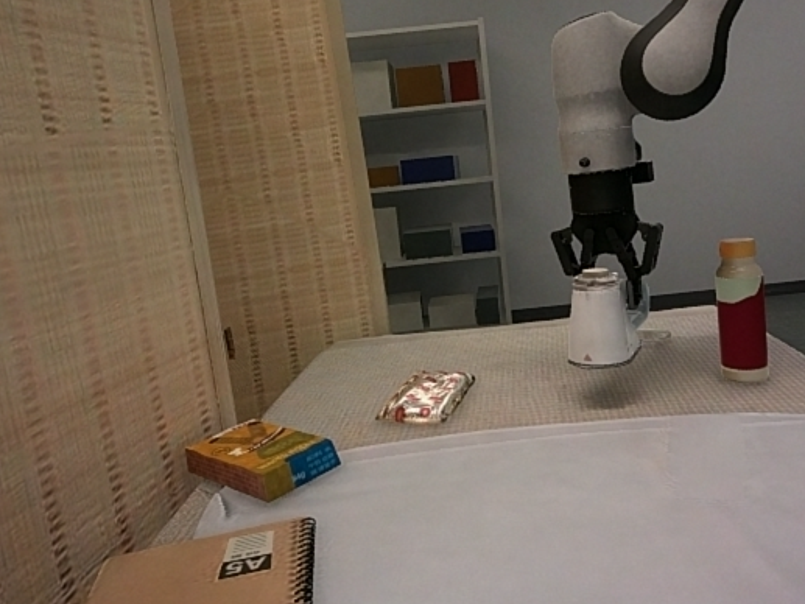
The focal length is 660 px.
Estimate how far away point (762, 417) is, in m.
0.679
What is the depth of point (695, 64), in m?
0.629
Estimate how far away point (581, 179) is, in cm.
76.5
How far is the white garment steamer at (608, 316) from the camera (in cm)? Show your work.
Actual span: about 10.8 cm
Edge pixels: (604, 368), (613, 272)
Apparent span = sqrt((613 - 604)^2 + (368 - 272)^2) = 96 px
Depth = focal length * actual span / apparent span = 660 * 10.8 / 96 = 74.3 cm
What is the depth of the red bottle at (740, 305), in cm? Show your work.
Actual span: about 14.8 cm
Edge pixels: (738, 258), (745, 382)
Apparent span = sqrt((745 - 738)^2 + (382 - 258)^2) = 124 px
Depth = focal length * actual span / apparent span = 660 * 14.8 / 124 = 78.8 cm
